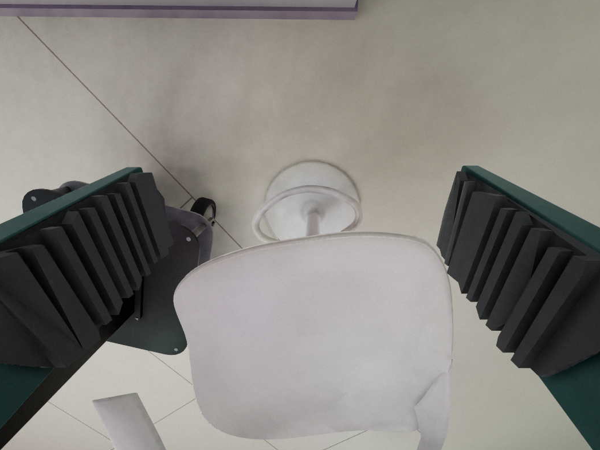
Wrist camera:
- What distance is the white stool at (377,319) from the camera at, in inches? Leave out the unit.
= 15.8
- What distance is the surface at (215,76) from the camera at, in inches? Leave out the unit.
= 38.0
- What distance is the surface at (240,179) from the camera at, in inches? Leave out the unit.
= 42.4
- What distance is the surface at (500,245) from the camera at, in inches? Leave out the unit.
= 2.0
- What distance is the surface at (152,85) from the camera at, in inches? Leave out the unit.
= 38.9
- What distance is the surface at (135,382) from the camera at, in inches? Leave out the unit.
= 59.2
